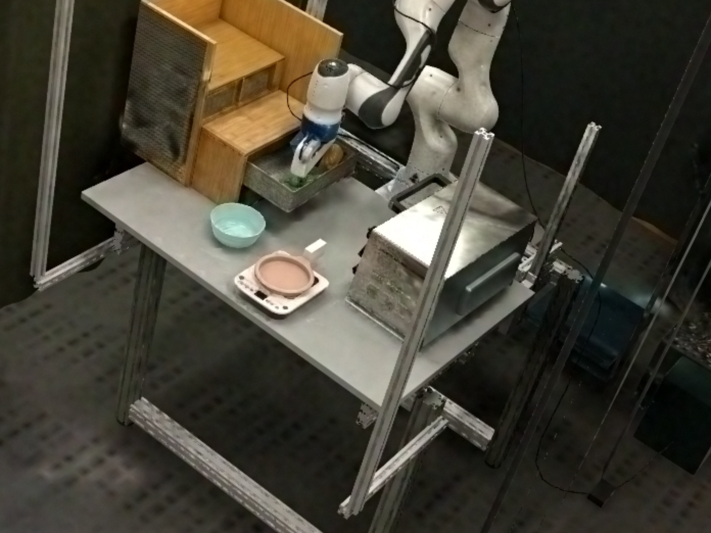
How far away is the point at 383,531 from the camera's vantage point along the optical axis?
3127 mm

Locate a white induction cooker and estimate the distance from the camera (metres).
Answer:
(262, 302), 2.752 metres

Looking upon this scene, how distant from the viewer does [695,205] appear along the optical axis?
12.181ft

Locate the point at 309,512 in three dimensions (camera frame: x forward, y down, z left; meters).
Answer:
(3.506, 0.673, 0.127)

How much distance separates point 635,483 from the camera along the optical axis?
12.765ft

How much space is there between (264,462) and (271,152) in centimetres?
97.5

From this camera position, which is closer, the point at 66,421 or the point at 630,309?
the point at 66,421

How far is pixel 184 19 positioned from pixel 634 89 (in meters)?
1.358

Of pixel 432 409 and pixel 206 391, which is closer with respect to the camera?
pixel 432 409

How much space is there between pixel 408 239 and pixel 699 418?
1.555 meters

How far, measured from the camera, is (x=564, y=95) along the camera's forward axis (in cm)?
381.3

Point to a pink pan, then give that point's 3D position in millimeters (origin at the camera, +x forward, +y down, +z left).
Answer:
(287, 280), at (2826, 30, 150)

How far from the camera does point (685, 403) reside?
12.731 feet

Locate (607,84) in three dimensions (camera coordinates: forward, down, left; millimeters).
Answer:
(3722, -531, -733)

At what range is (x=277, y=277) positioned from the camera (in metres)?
2.826

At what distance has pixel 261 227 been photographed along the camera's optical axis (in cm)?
295.5

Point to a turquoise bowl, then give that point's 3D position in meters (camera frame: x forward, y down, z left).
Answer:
(240, 219), at (2.990, -0.111, 0.269)

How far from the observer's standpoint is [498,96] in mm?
3951

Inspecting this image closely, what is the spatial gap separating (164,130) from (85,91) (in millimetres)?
219

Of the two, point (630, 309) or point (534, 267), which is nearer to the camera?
point (534, 267)
